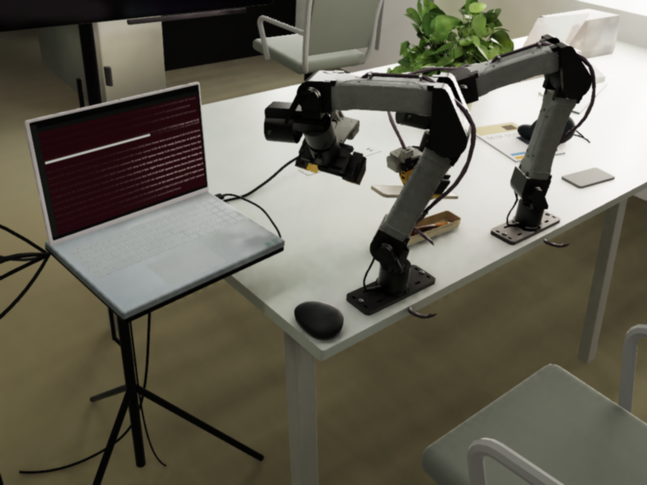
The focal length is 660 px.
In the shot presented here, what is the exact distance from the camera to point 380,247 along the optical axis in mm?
1268

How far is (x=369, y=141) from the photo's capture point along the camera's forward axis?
79.12 inches

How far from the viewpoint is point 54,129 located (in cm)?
115.0

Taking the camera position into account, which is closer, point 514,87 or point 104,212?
point 104,212

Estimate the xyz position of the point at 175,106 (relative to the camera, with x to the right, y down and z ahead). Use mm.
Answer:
(-292, -269, 1309)

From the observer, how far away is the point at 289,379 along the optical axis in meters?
1.38

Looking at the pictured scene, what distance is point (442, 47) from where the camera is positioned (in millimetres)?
2095

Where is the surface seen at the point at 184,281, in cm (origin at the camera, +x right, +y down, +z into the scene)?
(-24.2, 6.8, 115.5)

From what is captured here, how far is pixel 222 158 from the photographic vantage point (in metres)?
1.84

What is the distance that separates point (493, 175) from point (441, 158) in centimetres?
76.1

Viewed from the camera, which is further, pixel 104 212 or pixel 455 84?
pixel 104 212

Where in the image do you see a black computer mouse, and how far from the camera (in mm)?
(320, 323), 1221 mm

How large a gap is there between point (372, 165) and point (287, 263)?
555mm

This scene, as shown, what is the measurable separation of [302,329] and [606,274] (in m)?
1.34

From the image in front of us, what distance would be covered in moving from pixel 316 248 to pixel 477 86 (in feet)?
1.60

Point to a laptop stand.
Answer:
(139, 452)

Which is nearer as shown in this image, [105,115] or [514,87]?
[105,115]

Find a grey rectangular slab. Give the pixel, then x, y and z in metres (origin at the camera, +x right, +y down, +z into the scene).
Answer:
[584, 180], at (0.733, -0.174, 1.856)

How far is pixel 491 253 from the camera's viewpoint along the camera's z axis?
4.970 ft

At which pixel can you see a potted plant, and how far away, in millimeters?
(438, 23), 2120 millimeters

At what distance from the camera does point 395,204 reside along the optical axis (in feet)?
4.11
